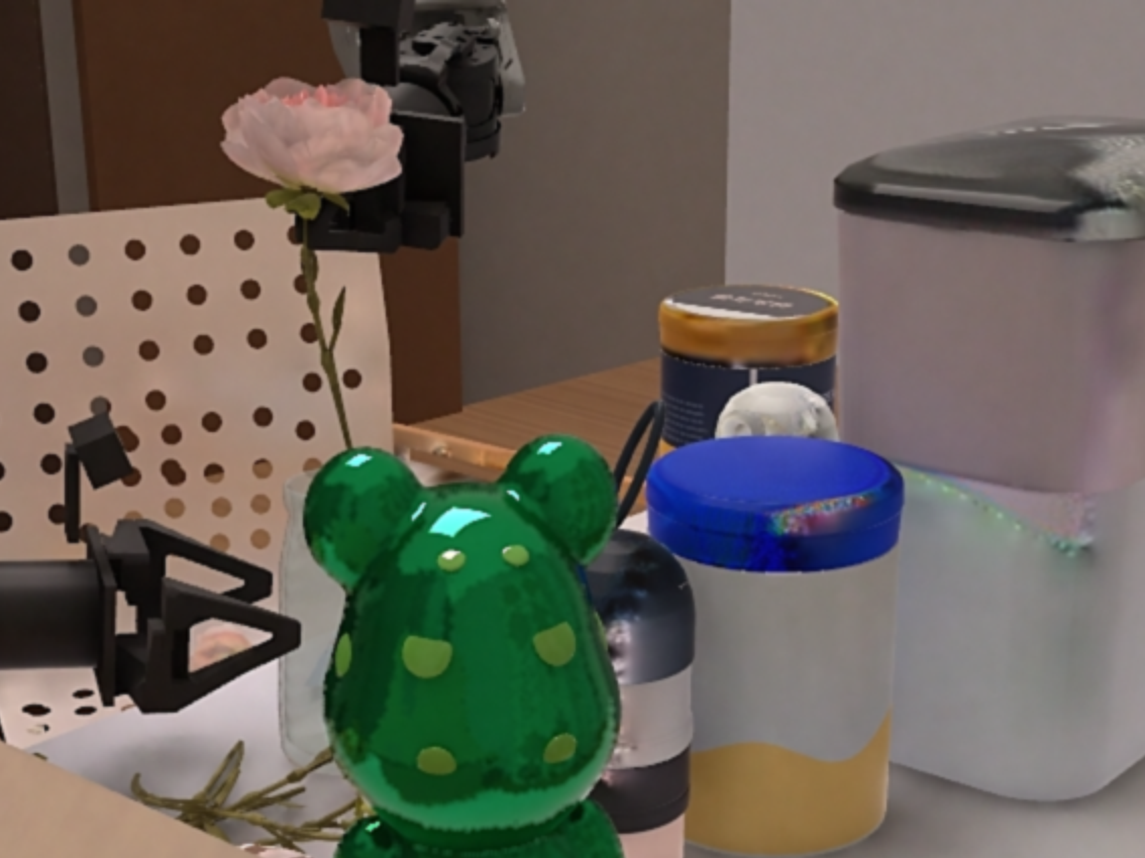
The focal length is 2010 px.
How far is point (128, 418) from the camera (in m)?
2.007
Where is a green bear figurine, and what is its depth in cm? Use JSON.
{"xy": [499, 810], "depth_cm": 71.7}
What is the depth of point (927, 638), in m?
1.072
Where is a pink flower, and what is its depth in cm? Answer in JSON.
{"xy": [320, 132], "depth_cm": 95.7}
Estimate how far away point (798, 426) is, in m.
1.123
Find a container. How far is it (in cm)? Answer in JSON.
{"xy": [1127, 566], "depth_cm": 103.5}
